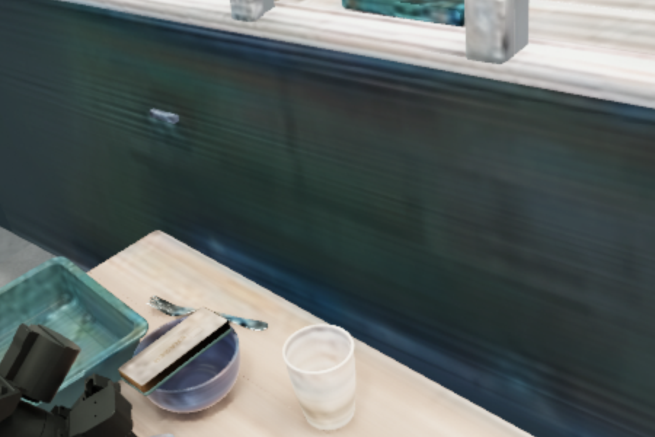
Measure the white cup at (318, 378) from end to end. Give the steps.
Actual size: about 12.7 cm
Edge pixels: (318, 324), (318, 428)
Apparent size = 428 - 324 = 104 px
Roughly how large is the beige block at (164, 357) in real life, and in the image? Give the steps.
Actual size: about 15.2 cm
Edge pixels: (129, 384), (221, 316)
Apparent size = sqrt((221 - 129)^2 + (384 - 316)^2) = 114 px
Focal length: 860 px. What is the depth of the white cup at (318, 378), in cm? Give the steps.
Depth = focal length * actual size / apparent size = 860 * 12.7 / 104 = 105.0 cm
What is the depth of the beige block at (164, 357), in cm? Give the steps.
Depth = focal length * actual size / apparent size = 860 * 15.2 / 114 = 114.7 cm
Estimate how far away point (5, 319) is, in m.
1.331
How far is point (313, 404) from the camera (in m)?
1.021
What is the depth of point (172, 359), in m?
1.081
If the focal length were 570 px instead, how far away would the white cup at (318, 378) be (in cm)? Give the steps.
Depth = focal length * actual size / apparent size = 570 * 12.7 / 104 = 69.6 cm
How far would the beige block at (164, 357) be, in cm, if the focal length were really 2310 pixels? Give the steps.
Depth = focal length * actual size / apparent size = 2310 * 15.2 / 114 = 308.0 cm
